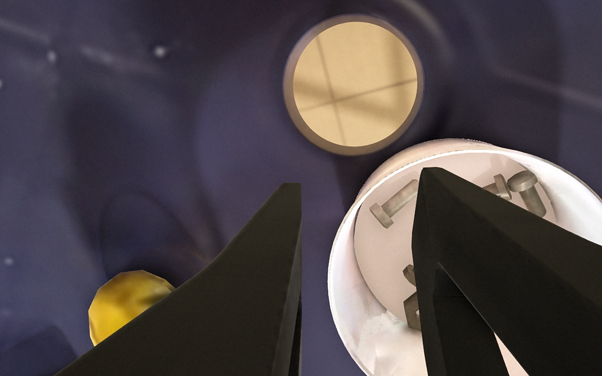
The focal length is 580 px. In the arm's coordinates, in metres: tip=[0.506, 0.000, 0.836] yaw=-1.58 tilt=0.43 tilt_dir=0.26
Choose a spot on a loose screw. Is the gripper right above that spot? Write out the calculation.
Loose screw: at (411, 188)
Spot straight below the gripper: (370, 89)
Error right in the picture ≈ 0.013 m
Error up in the picture ≈ -0.011 m
Picture right, in the arm's axes = (cos(yaw), sin(yaw)) = (cos(-1.58), sin(-1.58)) = (-0.009, -1.000)
Picture up, in the arm's axes = (-sin(yaw), cos(yaw)) = (1.000, -0.009)
Move = error right * picture right + error up * picture up = 0.013 * (-0.009, -1.000) + (-0.011) * (1.000, -0.009) = (-0.011, -0.013) m
Target = tip + move = (0.506, 0.000) + (-0.011, -0.013) = (0.495, -0.013) m
Length of the move = sqrt((-0.011)^2 + (-0.013)^2) = 0.017 m
Lined up (within 0.02 m)? 0.017 < 0.02, so yes
